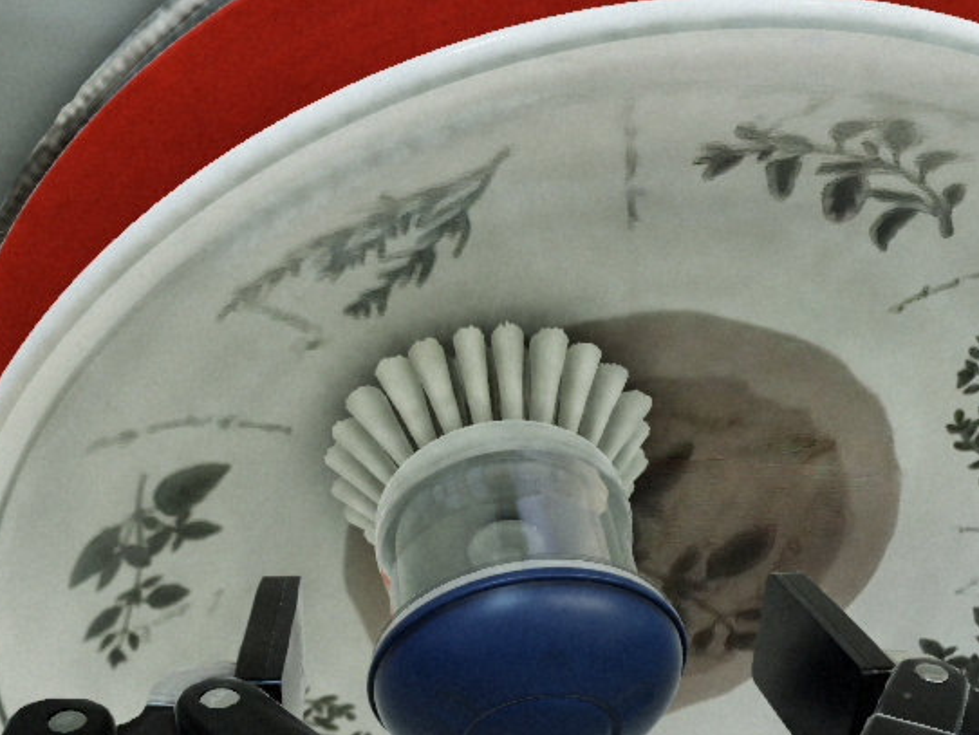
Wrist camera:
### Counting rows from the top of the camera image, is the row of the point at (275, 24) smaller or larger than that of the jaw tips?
Smaller.

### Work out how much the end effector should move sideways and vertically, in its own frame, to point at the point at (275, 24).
Left by 1.8 inches, up by 4.0 inches.

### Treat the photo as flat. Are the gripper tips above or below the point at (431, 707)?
Above.

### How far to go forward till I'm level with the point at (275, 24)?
0.9 inches.

